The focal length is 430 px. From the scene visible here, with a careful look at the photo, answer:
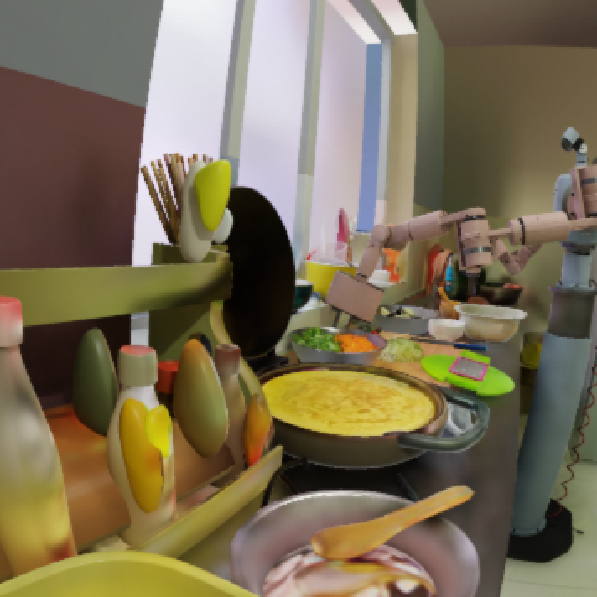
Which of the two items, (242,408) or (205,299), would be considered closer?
(242,408)

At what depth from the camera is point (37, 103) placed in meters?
0.429

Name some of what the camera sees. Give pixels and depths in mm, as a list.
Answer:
- black electric griddle (250, 314): 798 mm
- cream-white bowl (493, 327): 1370 mm

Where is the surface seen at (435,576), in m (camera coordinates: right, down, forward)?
(0.136, 0.287, 0.365)

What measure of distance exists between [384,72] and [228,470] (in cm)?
205.4

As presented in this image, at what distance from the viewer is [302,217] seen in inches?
51.99

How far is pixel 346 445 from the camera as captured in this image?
0.574 m

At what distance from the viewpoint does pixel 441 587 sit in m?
0.344

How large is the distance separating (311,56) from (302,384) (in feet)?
3.394

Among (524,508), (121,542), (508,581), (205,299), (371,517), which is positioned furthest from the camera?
(524,508)

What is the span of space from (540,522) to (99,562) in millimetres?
1665

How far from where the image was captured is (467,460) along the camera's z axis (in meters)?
0.642

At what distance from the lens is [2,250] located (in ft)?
1.424

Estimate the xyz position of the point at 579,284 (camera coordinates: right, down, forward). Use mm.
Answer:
(920, -15, 1214)

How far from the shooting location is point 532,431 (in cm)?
132.3

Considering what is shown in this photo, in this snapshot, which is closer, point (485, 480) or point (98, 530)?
point (98, 530)

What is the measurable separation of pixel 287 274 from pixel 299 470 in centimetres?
44.3

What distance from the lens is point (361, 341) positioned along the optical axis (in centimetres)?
108.1
